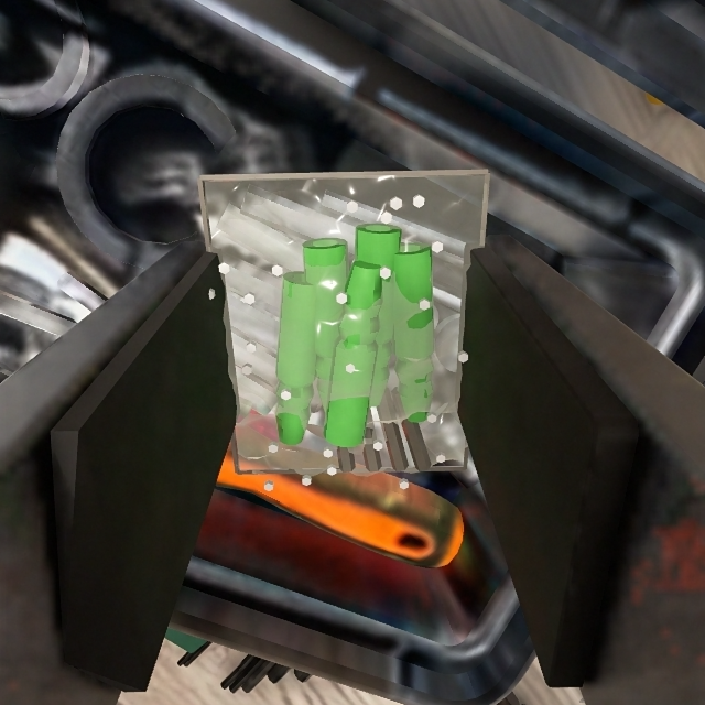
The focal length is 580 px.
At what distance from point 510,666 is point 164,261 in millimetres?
108

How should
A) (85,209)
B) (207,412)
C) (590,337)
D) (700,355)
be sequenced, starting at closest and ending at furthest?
(590,337), (207,412), (700,355), (85,209)

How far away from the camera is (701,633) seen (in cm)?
3.3

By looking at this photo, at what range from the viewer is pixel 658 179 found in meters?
0.098

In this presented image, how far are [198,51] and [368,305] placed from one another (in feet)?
0.249

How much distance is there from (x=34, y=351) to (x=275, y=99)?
0.079 meters

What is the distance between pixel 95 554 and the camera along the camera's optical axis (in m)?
0.044

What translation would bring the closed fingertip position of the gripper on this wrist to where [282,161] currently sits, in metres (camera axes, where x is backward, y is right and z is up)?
(-0.036, -0.015, 0.039)

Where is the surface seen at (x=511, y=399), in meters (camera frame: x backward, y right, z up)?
(-0.062, 0.017, -0.005)

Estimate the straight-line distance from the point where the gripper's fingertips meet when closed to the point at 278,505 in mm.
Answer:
60

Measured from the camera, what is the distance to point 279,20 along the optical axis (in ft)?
0.303

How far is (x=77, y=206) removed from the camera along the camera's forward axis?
0.424ft

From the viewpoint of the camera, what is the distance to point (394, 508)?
136mm

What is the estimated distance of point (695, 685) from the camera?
3.4cm

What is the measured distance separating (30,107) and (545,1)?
0.106 metres

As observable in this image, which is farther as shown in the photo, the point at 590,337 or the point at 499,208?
the point at 499,208

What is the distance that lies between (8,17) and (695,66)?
134 mm

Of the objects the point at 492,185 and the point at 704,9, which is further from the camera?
the point at 492,185

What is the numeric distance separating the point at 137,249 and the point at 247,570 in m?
0.075

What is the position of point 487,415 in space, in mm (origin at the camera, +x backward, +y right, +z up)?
(-74, 17, -8)

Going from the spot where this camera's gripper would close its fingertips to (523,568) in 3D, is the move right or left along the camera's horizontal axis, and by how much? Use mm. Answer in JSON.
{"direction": "right", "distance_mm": 18}

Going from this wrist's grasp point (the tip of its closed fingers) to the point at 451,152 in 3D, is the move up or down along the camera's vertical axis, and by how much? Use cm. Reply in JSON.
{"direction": "up", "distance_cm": 3.2}

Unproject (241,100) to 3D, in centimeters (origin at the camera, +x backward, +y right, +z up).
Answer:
(-12.8, -2.5, 5.6)

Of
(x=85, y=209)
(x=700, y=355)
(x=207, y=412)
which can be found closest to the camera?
(x=207, y=412)

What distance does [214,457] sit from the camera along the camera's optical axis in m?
0.079

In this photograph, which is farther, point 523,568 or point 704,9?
point 704,9

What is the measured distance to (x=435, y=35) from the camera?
3.52 inches
